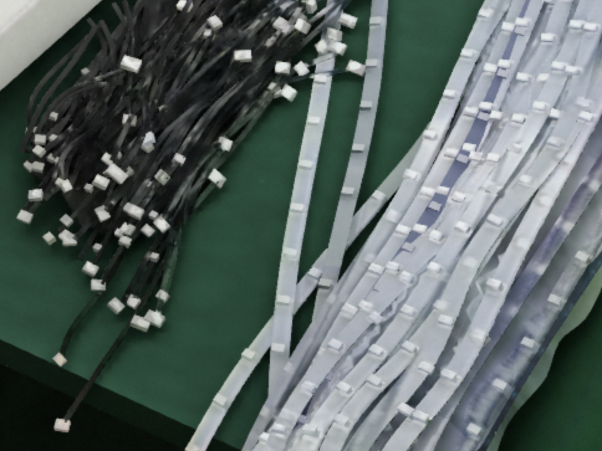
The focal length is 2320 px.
| the single led string located at (223, 403) ↔ the point at (238, 24) distance (millimetres) | 227 |
| distance camera to the point at (578, 129) (millimetres) | 1159 |
| measured depth of the point at (146, 215) (millimetres) | 1168 |
| the point at (238, 24)/the point at (319, 420) farther from lens | point at (238, 24) |
| camera range to the single led string located at (223, 403) (millimetres) | 1110 |
| depth reading for the point at (188, 1) (millimetres) | 1221 |
| estimated depth of the point at (434, 194) (millimetres) | 1157 |
| camera range to the point at (588, 47) (millimetres) | 1186 |
